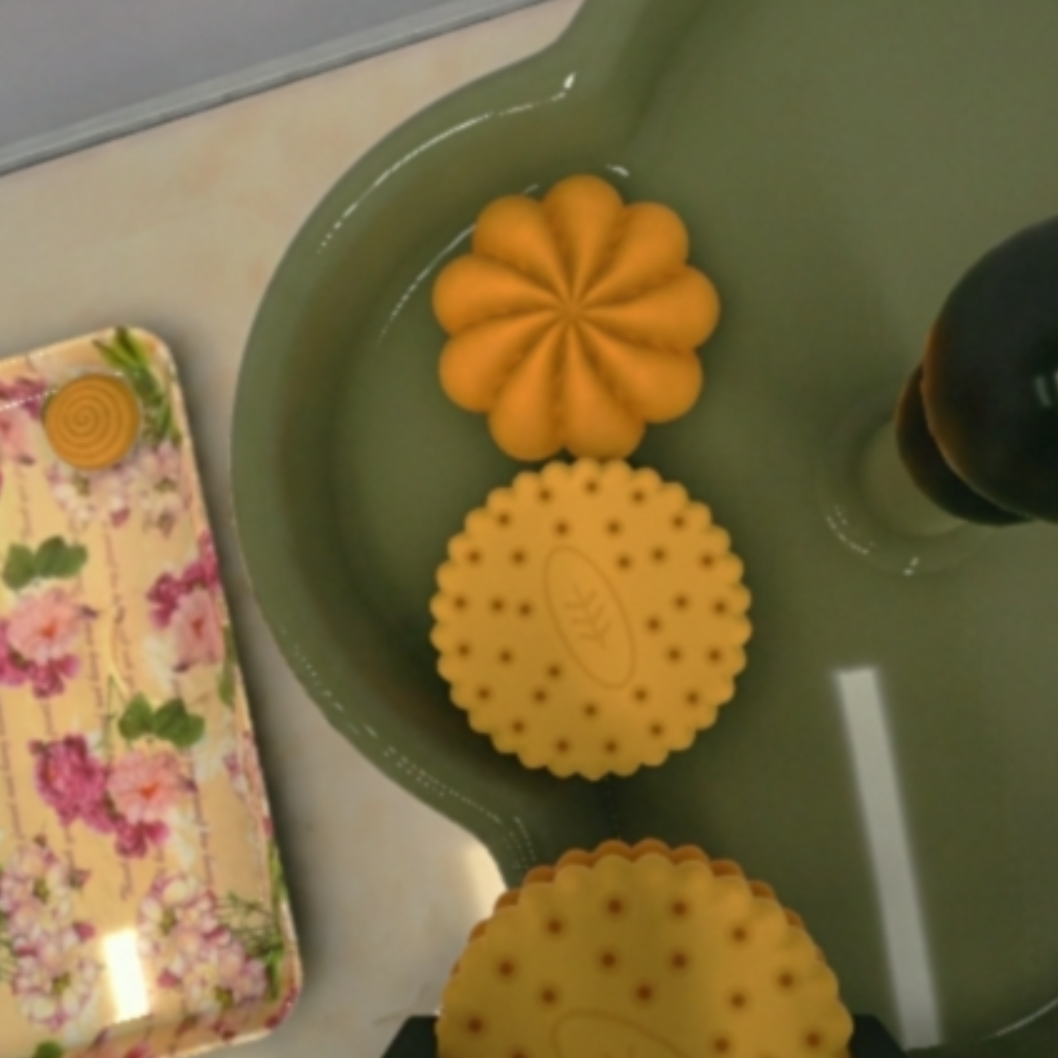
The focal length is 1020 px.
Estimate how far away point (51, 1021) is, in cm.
41.3
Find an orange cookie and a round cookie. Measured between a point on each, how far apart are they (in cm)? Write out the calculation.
Orange cookie: at (551, 371), depth: about 15.4 cm
Round cookie: at (564, 601), depth: about 14.8 cm
Gap across the image: about 3.5 cm
Depth gap = 15.4 - 14.8 = 0.6 cm
Distance = sqrt(gap across the image^2 + depth gap^2) = sqrt(3.5^2 + 0.6^2) = 3.6 cm
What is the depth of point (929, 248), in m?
0.16
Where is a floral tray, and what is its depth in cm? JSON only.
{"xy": [71, 841], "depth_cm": 42.1}
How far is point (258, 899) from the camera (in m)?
0.41
